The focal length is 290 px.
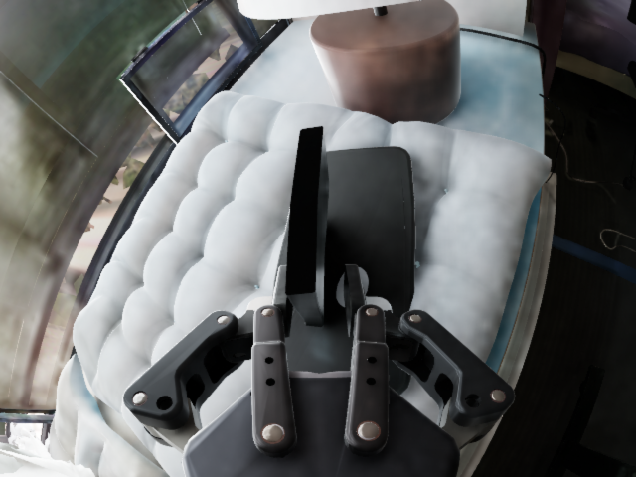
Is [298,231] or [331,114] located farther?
[331,114]

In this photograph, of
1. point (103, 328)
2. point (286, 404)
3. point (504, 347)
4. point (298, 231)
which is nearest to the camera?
point (286, 404)

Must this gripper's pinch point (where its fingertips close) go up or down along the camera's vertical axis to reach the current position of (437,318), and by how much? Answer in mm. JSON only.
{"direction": "down", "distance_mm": 27}

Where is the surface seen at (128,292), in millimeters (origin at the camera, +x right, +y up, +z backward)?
(-218, -62, -280)

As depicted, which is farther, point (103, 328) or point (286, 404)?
point (103, 328)

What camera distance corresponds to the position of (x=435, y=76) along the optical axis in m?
0.228

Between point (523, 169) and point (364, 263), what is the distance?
15.3cm

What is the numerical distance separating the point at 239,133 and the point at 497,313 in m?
0.299

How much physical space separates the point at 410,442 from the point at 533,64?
461 mm

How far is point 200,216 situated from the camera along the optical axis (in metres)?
0.270

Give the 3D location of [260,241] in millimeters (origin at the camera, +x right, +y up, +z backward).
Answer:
(-49, -3, -244)

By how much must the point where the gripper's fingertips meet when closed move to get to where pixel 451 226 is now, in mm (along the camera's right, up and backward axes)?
(92, 32, -22)

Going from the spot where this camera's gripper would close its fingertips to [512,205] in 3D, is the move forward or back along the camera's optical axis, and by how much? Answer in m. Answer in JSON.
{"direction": "forward", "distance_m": 0.026}

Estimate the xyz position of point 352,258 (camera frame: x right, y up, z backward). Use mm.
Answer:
(24, -14, -203)

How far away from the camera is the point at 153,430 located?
7.3 centimetres

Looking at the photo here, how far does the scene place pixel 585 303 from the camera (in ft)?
2.431

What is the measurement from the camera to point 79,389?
0.255m

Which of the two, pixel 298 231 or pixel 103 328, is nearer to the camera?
pixel 298 231

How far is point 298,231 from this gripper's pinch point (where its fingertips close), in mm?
56

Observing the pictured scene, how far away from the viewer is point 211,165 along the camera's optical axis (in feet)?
0.937

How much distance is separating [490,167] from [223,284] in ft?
0.786

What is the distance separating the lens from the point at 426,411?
0.148 meters

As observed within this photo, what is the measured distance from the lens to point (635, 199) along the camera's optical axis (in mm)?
755

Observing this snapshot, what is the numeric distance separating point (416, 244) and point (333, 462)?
0.168m

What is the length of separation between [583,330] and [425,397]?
109.9 centimetres

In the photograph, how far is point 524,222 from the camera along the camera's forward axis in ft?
0.618

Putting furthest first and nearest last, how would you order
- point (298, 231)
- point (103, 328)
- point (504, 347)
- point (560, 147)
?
point (560, 147) → point (103, 328) → point (504, 347) → point (298, 231)
